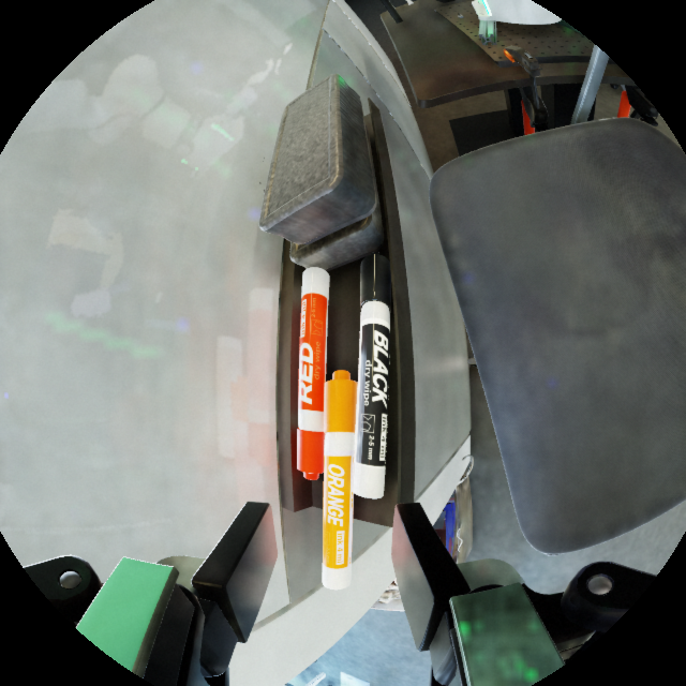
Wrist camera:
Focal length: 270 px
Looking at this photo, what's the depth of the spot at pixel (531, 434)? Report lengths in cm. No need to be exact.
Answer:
About 20 cm.
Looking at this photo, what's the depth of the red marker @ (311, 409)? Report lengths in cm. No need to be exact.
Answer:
About 14 cm.
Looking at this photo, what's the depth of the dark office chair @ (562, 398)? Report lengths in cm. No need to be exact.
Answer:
About 18 cm.
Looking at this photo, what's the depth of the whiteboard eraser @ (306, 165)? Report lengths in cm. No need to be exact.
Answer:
About 11 cm.
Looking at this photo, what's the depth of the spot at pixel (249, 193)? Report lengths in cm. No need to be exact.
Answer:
About 15 cm.
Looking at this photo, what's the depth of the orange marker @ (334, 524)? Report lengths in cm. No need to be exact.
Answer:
About 12 cm.
